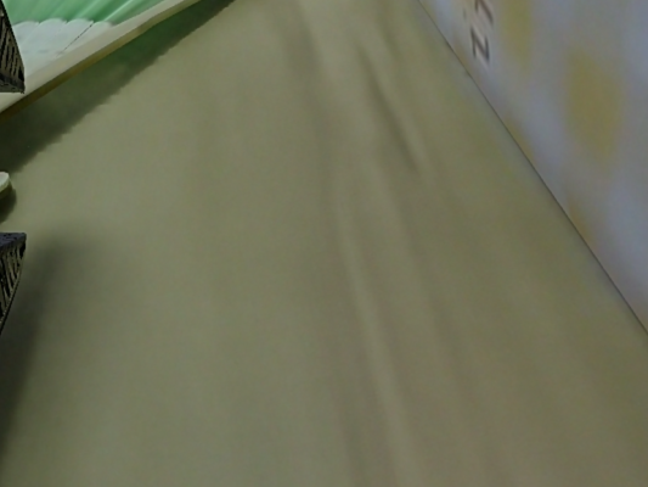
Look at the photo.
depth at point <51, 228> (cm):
23
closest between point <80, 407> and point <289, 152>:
point <80, 407>
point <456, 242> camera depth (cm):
22
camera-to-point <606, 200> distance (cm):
21
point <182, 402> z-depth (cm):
18
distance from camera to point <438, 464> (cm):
17
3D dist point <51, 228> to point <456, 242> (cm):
11
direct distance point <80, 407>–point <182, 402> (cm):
2
